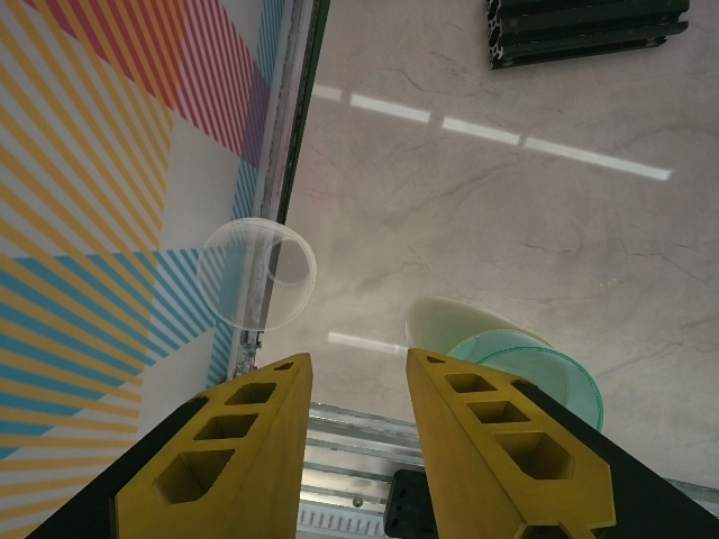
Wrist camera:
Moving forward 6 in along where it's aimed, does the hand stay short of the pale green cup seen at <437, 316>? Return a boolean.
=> false
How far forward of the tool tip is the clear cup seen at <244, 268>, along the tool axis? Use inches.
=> 4.7 in
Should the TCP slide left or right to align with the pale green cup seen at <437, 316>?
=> right
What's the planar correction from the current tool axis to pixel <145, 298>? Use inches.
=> left: 5.4 in, down: 0.5 in
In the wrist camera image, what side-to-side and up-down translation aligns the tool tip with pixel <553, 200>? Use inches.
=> right: 7.6 in, up: 1.3 in
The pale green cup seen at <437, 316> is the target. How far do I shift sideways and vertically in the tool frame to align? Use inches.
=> right: 2.3 in, down: 1.2 in
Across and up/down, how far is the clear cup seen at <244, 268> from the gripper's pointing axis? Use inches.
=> left: 3.7 in, down: 0.6 in
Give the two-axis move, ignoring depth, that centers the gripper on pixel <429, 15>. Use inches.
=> right: 2.7 in, up: 7.2 in
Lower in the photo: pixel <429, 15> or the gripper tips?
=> the gripper tips
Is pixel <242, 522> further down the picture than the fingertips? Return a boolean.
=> true
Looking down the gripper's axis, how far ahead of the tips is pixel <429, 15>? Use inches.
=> 8.2 in
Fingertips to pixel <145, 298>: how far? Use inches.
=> 6.1 in
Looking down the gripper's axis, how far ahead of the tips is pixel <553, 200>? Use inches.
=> 6.3 in
